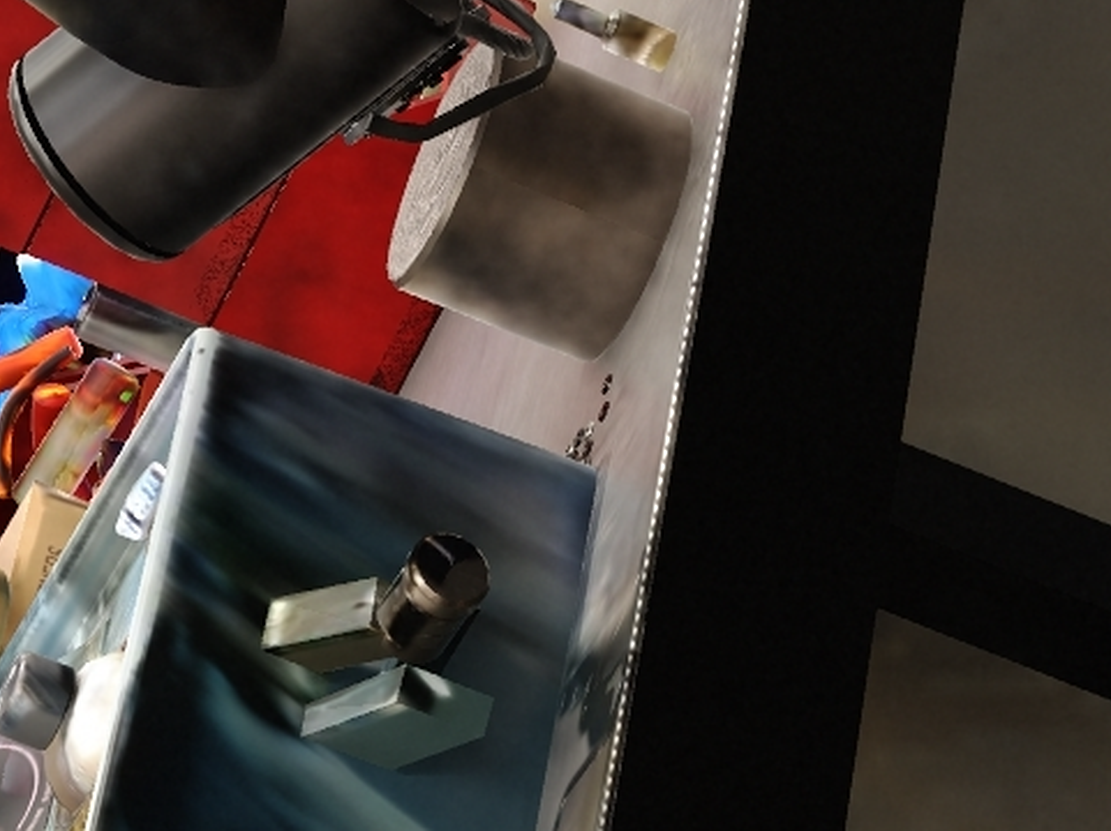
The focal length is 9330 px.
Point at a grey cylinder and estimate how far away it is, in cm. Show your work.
Location: (550, 255)
Opposite edges: (491, 325), (591, 72)
Size in the image = √((591 - 491)² + (325 - 72)²) = 272 px
Actual size ≈ 9.0 cm
Distance = focal length × actual size / size in the image = 9330 × 9.0 / 272 = 308.7 cm
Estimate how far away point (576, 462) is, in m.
3.052
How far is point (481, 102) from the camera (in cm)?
279.2
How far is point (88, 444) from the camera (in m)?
3.761
